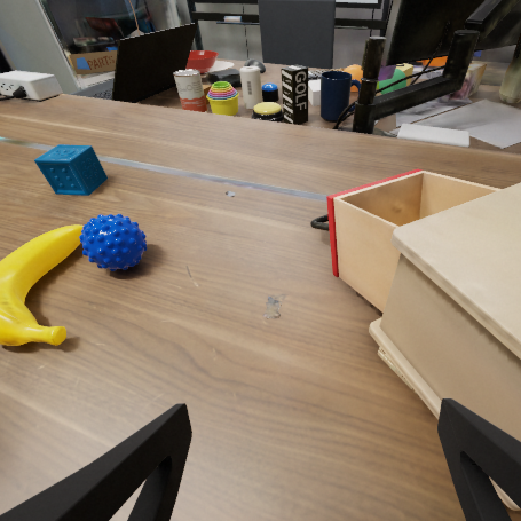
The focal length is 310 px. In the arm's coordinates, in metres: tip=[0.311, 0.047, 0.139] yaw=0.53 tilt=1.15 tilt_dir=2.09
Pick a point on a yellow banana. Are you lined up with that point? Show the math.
Yellow banana: at (1, 318)
Where the gripper would land if lowered vertically: (310, 496)
Offset right in the picture ≈ -0.259 m
Offset up in the picture ≈ 0.119 m
Picture right, in the arm's axes = (cos(yaw), sin(yaw)) = (cos(0.53), sin(0.53)) = (0.863, 0.506)
Picture up, in the arm's axes = (-sin(yaw), cos(yaw)) = (-0.506, 0.863)
Move = offset right × picture right + offset up × picture up = -0.259 × (0.863, 0.506) + 0.119 × (-0.506, 0.863) = (-0.284, -0.028) m
Goal = tip + move = (0.311, 0.047) + (-0.284, -0.028) = (0.027, 0.019) m
Distance to move = √((-0.284)² + (-0.028)²) = 0.285 m
Lined up (within 0.02 m)? 0.285 ≥ 0.02, so no
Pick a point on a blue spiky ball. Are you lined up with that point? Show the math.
Blue spiky ball: at (112, 237)
Where the gripper would land if lowered vertically: (310, 496)
Offset right in the picture ≈ -0.196 m
Offset up in the picture ≈ 0.209 m
Picture right, in the arm's axes = (cos(yaw), sin(yaw)) = (cos(0.53), sin(0.53)) = (0.863, 0.506)
Picture up, in the arm's axes = (-sin(yaw), cos(yaw)) = (-0.506, 0.863)
Move = offset right × picture right + offset up × picture up = -0.196 × (0.863, 0.506) + 0.209 × (-0.506, 0.863) = (-0.275, 0.081) m
Goal = tip + move = (0.311, 0.047) + (-0.275, 0.081) = (0.036, 0.128) m
Distance to move = √((-0.275)² + 0.081²) = 0.287 m
Lined up (within 0.02 m)? 0.287 ≥ 0.02, so no
